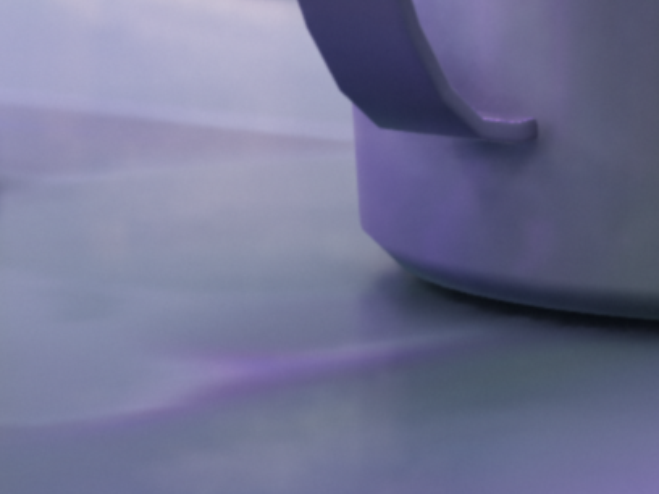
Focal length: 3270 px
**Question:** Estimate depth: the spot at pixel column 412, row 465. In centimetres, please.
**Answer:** about 21.3 cm

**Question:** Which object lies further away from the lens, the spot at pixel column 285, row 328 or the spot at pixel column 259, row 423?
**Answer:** the spot at pixel column 285, row 328

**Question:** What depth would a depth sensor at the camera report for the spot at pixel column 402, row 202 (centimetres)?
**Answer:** about 26.9 cm

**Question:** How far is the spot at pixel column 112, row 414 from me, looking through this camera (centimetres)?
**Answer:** about 23.1 cm

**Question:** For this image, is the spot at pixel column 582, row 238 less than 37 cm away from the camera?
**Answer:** yes

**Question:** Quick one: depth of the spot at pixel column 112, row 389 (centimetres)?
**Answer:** about 23.9 cm

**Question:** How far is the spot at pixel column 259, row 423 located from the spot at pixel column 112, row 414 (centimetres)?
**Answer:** about 1.1 cm

